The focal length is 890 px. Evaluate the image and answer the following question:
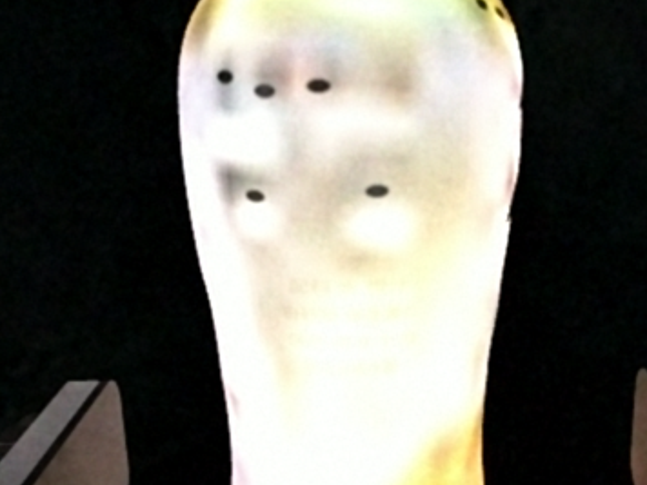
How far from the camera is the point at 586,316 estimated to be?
0.737 ft

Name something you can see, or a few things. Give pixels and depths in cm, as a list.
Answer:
- drink bottle (391, 95): 14.9 cm

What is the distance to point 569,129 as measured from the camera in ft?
0.700

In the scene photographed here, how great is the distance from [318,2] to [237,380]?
7.6cm

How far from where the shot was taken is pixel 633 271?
22.1 centimetres

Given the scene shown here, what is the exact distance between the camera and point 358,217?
0.154 meters

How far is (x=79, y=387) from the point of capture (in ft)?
0.467

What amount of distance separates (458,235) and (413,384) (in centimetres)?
3.0

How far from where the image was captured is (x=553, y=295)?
0.224 meters

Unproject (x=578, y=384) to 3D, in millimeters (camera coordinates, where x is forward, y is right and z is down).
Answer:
(229, 67, 37)

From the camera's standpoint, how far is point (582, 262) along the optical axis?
8.71 inches

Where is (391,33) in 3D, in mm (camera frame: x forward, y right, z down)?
(148, 11, -34)

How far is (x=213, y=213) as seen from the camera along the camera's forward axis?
6.60 inches
